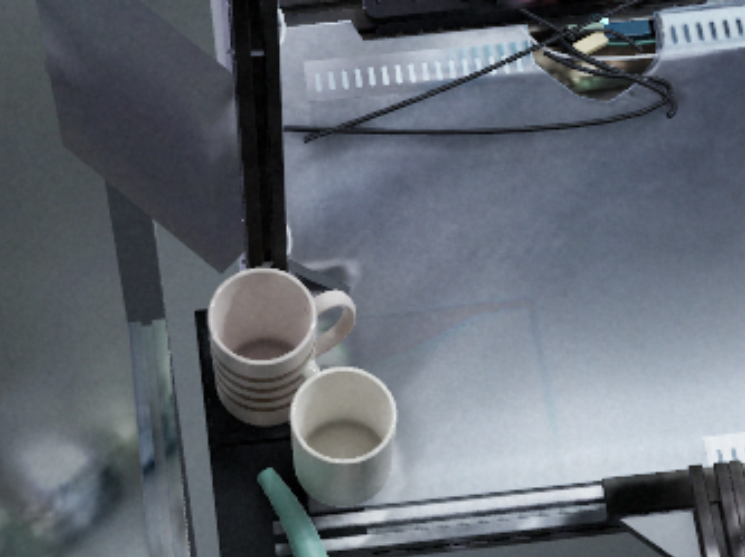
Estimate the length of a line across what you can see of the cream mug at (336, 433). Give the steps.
Physical size ≈ 7.6 cm
Edges: (290, 433), (395, 433)
Size in pixels = 395 − 290 = 105 px
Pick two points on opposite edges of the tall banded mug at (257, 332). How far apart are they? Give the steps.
Physical size ≈ 8.5 cm
Edges: (210, 300), (306, 366)
Size in pixels = √((306 − 210)² + (366 − 300)²) = 116 px
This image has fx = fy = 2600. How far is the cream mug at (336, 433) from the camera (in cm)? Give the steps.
Depth = focal length × physical size / size in pixels = 2600 × 7.6 / 105 = 188.2 cm
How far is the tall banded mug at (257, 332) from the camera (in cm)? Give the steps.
Depth = focal length × physical size / size in pixels = 2600 × 8.5 / 116 = 190.5 cm
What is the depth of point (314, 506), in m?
1.955
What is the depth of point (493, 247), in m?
2.050
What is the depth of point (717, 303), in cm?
202.6
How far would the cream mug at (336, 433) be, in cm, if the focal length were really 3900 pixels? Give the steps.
Depth = focal length × physical size / size in pixels = 3900 × 7.6 / 105 = 282.3 cm
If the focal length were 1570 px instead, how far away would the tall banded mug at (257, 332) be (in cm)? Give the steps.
Depth = focal length × physical size / size in pixels = 1570 × 8.5 / 116 = 115.0 cm
